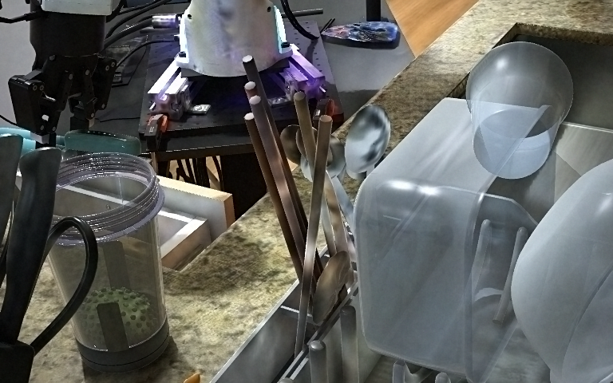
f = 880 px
Distance of the chopstick seen at (323,144) relative to the kitchen scissors seen at (38,342)?
Answer: 211 millimetres.
Judge whether the cutlery seen at (373,120) lies more than 300 millimetres away from the camera. Write 1 for yes and 0 for no.
Answer: 1
Camera-to-kitchen scissors seen at (38,342) range?
Answer: 524 millimetres.
Would you say the spot at (57,229) sits under 730 millimetres away from the camera? Write 1 for yes and 0 for no.
Answer: 1
From the camera, how far is the chopstick seen at (323,144)?
Answer: 473 millimetres.
how far is it the black kitchen utensil seen at (25,256) to the cutlery seen at (373,120)
Answer: 228 millimetres.
